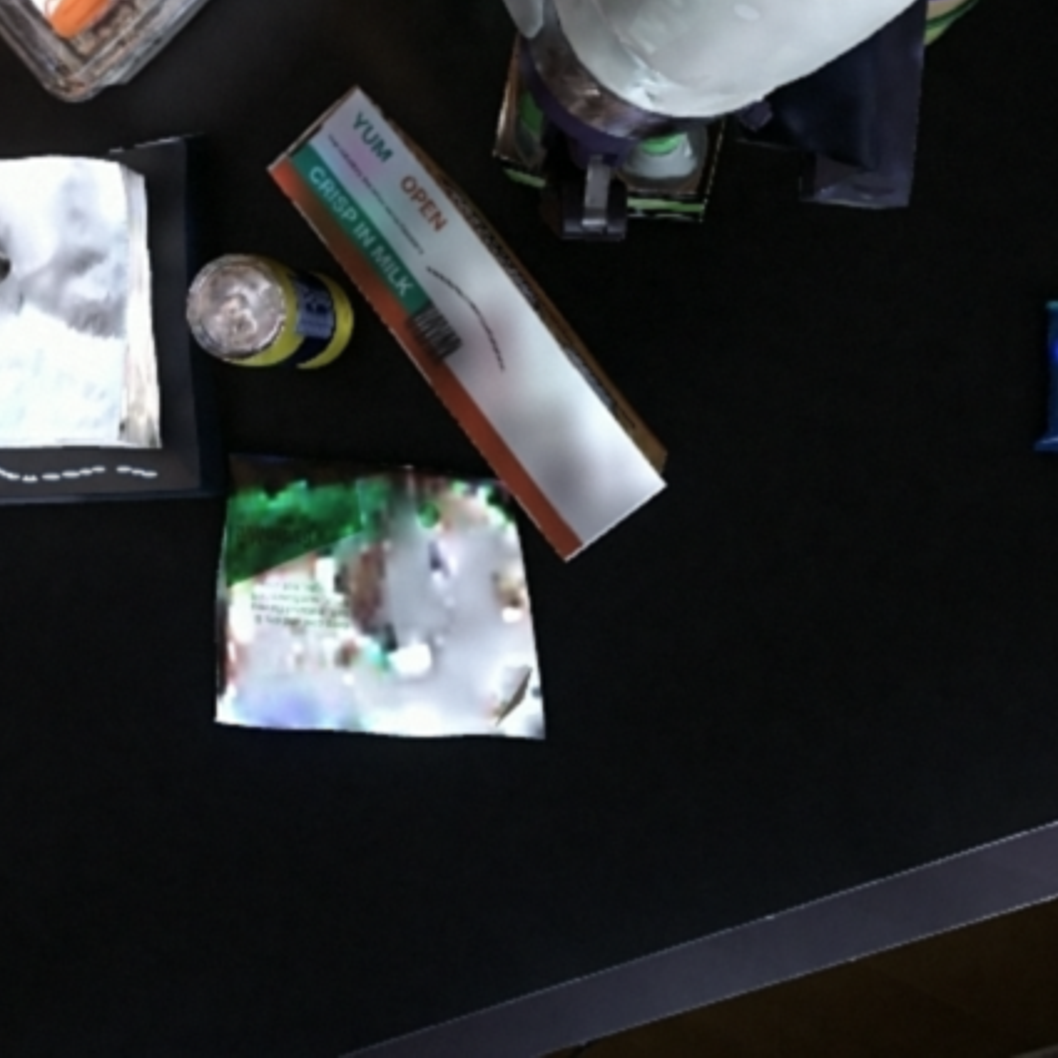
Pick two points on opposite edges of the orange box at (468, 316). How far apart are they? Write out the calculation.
Actual span ≈ 19.3 cm
Edges: (317, 121), (624, 517)
Span in the image = sqrt((624 - 317)^2 + (517 - 121)^2) = 501 px
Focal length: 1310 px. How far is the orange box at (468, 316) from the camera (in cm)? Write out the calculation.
Depth = focal length * actual span / span in the image = 1310 * 19.3 / 501 = 50.5 cm
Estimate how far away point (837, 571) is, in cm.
75.3
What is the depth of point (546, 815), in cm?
79.7
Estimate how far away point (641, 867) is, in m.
0.786
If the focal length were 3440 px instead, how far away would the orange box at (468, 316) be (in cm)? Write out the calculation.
Depth = focal length * actual span / span in the image = 3440 * 19.3 / 501 = 132.5 cm
